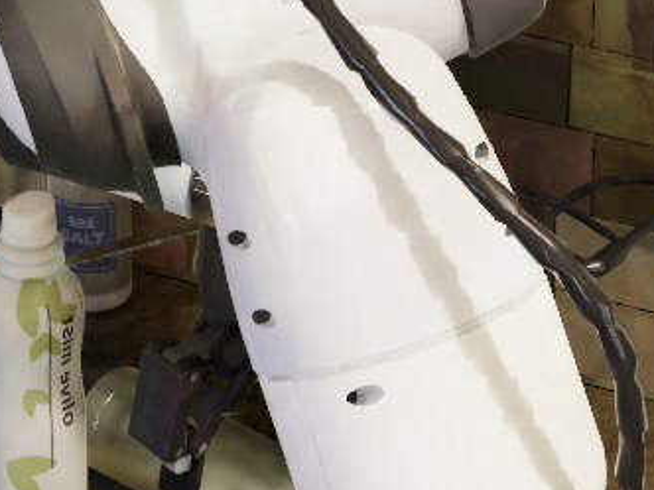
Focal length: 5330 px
Prompt: depth of the spot at pixel x=633, y=329
Report lengths in m. Reply in plain English.
Response: Depth: 2.73 m.

Prompt: depth of the spot at pixel x=215, y=75
Report lengths in m. Reply in plain English.
Response: Depth: 1.91 m.

Prompt: depth of the spot at pixel x=320, y=441
Report lengths in m. Reply in plain English.
Response: Depth: 1.89 m.

Prompt: depth of the spot at pixel x=105, y=111
Report lengths in m. Reply in plain English.
Response: Depth: 1.92 m.

Prompt: depth of the spot at pixel x=339, y=284
Report lengths in m. Reply in plain English.
Response: Depth: 1.86 m.

Prompt: depth of the spot at pixel x=511, y=85
Report lengths in m. Reply in plain English.
Response: Depth: 2.68 m.

Prompt: How far does the camera sit from the spot at pixel x=160, y=95, in m? Reply in plain English.
Response: That's 1.92 m.

